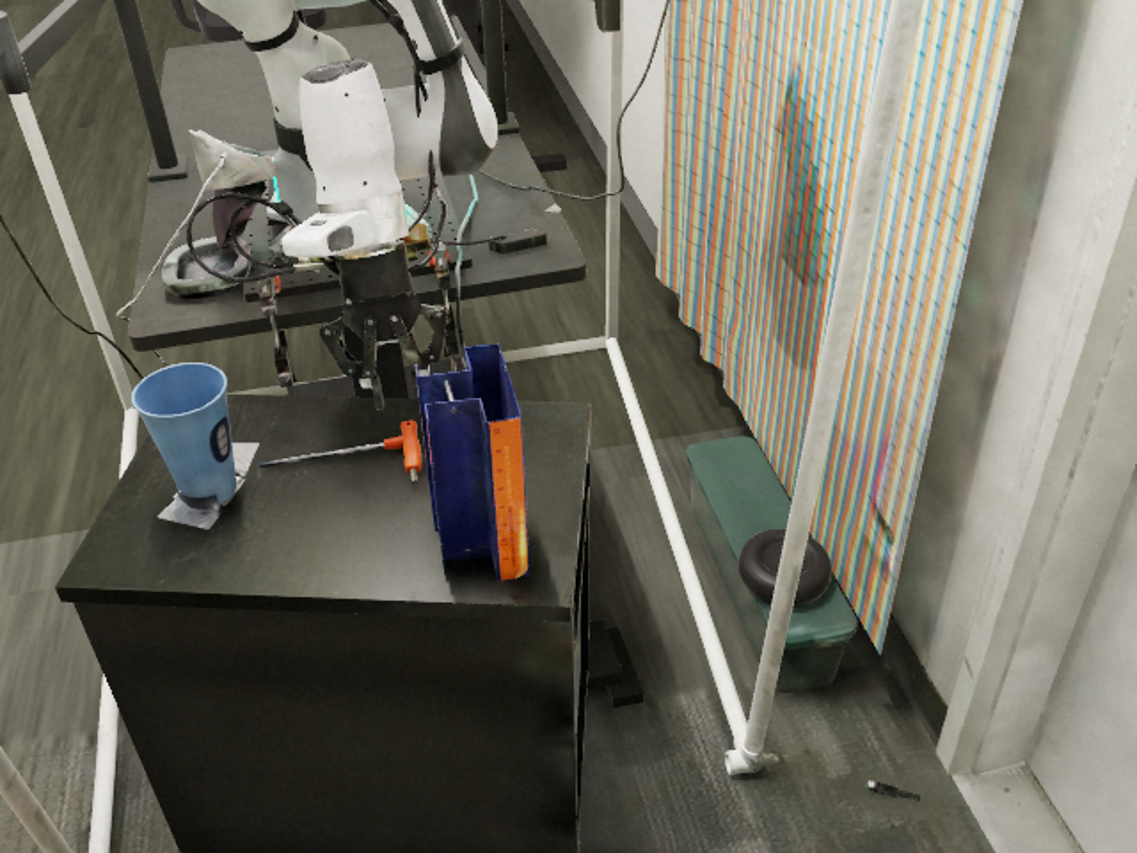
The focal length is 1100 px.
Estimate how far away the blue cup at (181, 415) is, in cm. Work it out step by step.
Actual size ≈ 13.6 cm
Opposite edges: (176, 364), (189, 497)
Size in the image = sqrt((189 - 176)^2 + (497 - 364)^2) = 134 px
Depth = focal length * actual size / size in the image = 1100 * 13.6 / 134 = 111.6 cm
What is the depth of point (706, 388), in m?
2.938
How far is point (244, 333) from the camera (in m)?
1.424
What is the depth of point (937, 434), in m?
1.854
